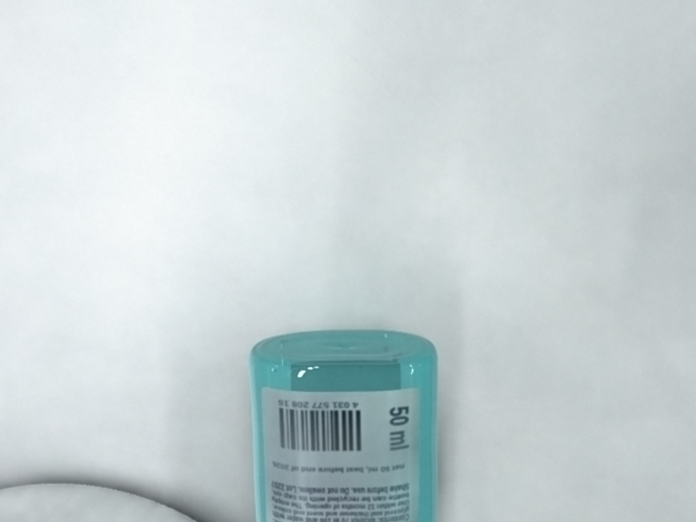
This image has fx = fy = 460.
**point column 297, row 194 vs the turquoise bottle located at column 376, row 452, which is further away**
point column 297, row 194

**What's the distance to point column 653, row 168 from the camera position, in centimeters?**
roughly 12.7 cm

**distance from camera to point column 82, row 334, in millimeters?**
roughly 138 mm

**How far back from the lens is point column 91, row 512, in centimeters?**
roughly 13.2 cm

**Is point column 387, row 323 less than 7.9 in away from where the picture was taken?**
yes

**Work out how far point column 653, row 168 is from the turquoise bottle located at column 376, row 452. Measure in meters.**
roughly 0.109 m

